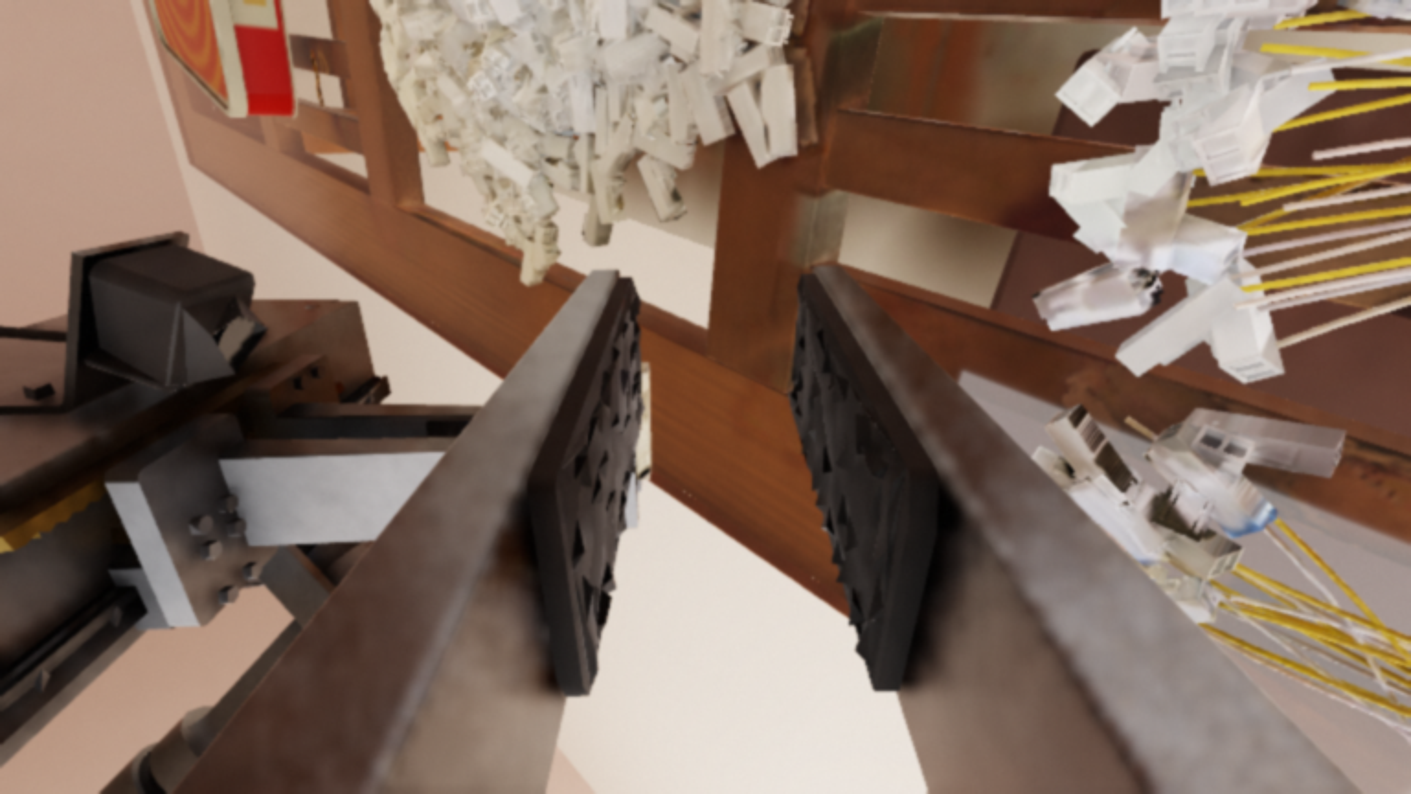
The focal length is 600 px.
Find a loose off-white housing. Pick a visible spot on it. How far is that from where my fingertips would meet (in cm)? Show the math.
Where the fingertips would meet: pixel (717, 345), depth ≈ 9.1 cm
Loose off-white housing: pixel (658, 190), depth ≈ 26.0 cm
Forward = object depth − fingertip depth = 26.0 − 9.1 = 16.9 cm
Right of the fingertips ≈ -2.2 cm
Down from the fingertips ≈ -8.1 cm
Distance = √(forward² + right² + down²) = √(16.9² + (-2.2)² + (-8.1)²) = 18.9 cm
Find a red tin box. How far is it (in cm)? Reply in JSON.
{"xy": [269, 50], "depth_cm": 51.8}
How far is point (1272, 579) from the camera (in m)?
0.16
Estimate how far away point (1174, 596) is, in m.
0.17
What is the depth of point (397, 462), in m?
0.13
